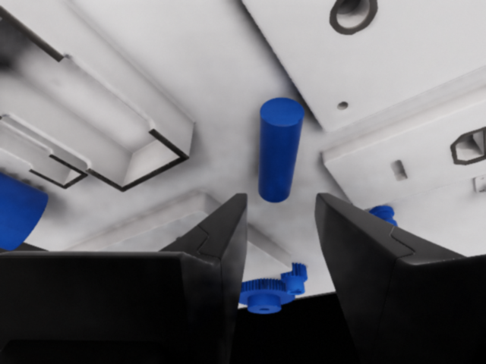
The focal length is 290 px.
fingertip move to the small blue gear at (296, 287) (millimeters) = 26 right, then 118 down, then 81 forward
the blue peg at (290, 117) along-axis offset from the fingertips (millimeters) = 6
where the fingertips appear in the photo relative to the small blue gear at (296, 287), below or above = above
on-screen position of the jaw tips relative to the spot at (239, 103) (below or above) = below
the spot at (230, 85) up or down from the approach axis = up
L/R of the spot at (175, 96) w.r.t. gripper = left
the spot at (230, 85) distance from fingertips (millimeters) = 49
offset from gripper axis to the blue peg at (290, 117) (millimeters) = 2 right, then 33 up
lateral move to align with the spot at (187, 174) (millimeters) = 44 left
